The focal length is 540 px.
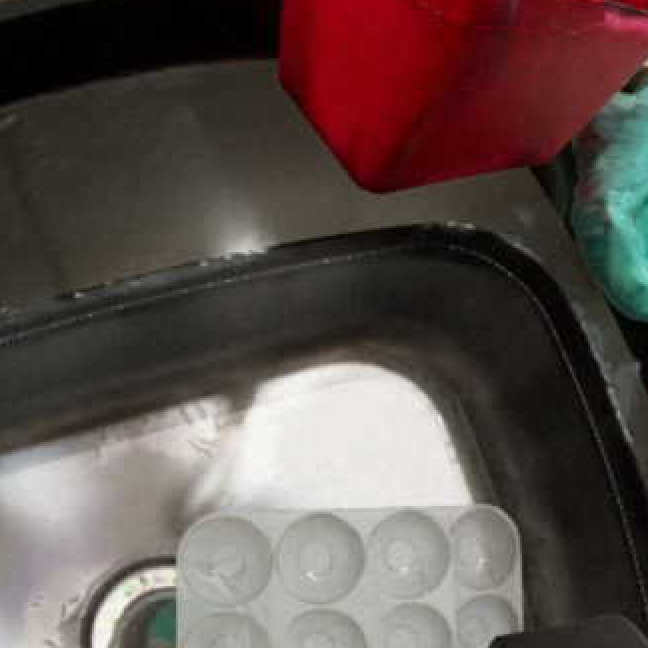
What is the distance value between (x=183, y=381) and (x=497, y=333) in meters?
0.187

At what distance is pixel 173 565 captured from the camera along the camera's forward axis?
0.891 ft

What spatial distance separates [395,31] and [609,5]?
0.274ft

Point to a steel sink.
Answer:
(421, 289)

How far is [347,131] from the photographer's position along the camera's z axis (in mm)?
229

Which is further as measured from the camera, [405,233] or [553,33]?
[405,233]

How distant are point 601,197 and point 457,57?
112mm

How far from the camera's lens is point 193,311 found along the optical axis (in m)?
0.251

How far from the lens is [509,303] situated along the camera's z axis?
0.295 metres

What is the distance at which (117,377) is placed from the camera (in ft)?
0.905

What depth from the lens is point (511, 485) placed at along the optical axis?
0.316 meters

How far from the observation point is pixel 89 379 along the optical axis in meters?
0.266

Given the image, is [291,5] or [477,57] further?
[291,5]

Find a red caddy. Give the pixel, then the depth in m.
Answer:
(481,59), 0.172 m

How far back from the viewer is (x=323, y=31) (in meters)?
0.208

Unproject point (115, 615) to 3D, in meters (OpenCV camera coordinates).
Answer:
(-0.113, 0.160, 0.250)

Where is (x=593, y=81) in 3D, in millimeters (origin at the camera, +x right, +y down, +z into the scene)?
(127, -115, 215)

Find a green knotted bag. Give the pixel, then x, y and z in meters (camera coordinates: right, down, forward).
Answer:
(631, 153), at (0.158, -0.092, 0.240)

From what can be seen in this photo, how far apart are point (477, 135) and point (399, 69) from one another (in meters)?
0.061

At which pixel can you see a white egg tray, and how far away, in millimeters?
(365,601), 256 millimeters

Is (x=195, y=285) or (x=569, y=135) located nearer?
(x=195, y=285)
